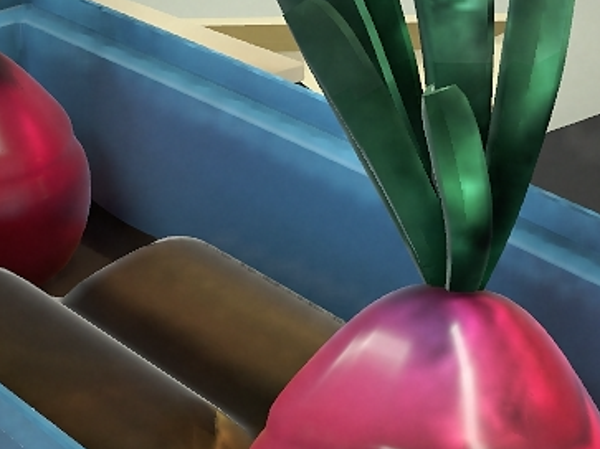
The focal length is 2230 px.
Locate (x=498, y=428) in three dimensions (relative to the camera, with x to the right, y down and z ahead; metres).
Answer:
(0.026, 0.027, 0.296)

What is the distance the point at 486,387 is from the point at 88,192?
166 millimetres

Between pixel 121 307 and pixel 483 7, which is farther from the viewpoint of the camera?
pixel 121 307

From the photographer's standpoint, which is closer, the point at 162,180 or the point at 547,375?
the point at 547,375

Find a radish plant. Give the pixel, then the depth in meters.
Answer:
(387, 401), 0.298 meters

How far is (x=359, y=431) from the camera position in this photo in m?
0.30

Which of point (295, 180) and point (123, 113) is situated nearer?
point (295, 180)

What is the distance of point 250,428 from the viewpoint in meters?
0.35

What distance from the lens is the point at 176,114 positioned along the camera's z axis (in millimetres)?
437

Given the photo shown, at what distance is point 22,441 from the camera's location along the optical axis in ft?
1.00

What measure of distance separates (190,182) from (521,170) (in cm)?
14.4

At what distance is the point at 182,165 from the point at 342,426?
0.15 meters

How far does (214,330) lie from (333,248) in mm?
30

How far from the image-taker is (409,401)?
297 mm

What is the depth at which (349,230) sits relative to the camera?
1.291ft

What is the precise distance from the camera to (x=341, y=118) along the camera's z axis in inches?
12.06

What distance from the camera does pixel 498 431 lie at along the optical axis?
296mm

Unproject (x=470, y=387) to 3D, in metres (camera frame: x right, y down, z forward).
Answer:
(0.023, 0.022, 0.298)
